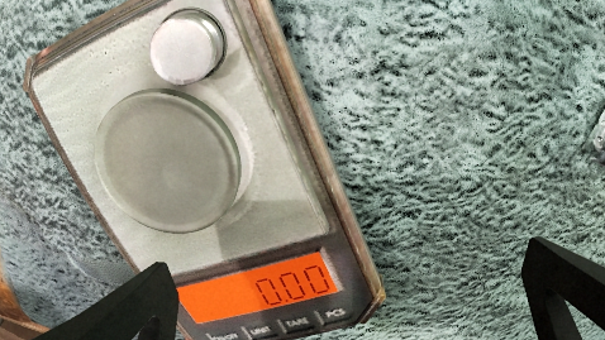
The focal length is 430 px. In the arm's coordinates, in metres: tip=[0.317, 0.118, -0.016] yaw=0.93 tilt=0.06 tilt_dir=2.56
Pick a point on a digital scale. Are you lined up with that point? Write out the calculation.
Digital scale: at (249, 162)
Where the gripper would land: (345, 210)
Gap right in the image: about -0.027 m
Gap up in the image: about 0.022 m
Image right, in the arm's axes = (cos(yaw), sin(yaw)) = (cos(0.93), sin(0.93)) = (0.598, 0.802)
Image up, in the arm's axes = (-sin(yaw), cos(yaw)) = (-0.802, 0.598)
Move = gap right * image right + gap up * image up = -0.027 * (0.598, 0.802) + 0.022 * (-0.802, 0.598) = (-0.034, -0.008) m
New position = tip + move = (0.317, 0.118) + (-0.034, -0.008) = (0.283, 0.110) m
Distance to move = sqrt((-0.034)^2 + (-0.008)^2) = 0.035 m
Lined up (within 0.02 m)? 0.035 >= 0.02, so no
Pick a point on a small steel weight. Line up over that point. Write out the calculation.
Small steel weight: at (184, 65)
Where the gripper would land: (345, 210)
Gap right in the image: about -0.037 m
Gap up in the image: about 0.055 m
Image right, in the arm's axes = (cos(yaw), sin(yaw)) = (cos(0.93), sin(0.93)) = (0.598, 0.802)
Image up, in the arm's axes = (-sin(yaw), cos(yaw)) = (-0.802, 0.598)
Move = gap right * image right + gap up * image up = -0.037 * (0.598, 0.802) + 0.055 * (-0.802, 0.598) = (-0.066, 0.003) m
New position = tip + move = (0.317, 0.118) + (-0.066, 0.003) = (0.251, 0.121) m
Distance to move = sqrt((-0.066)^2 + 0.003^2) = 0.066 m
Lined up before moving (within 0.02 m)? 0.066 >= 0.02, so no
